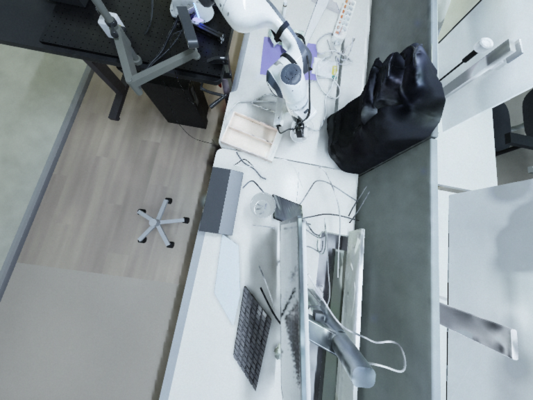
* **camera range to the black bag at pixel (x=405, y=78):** 22 inches
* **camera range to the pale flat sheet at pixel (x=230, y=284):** 32 inches
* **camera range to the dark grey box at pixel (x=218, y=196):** 33 inches
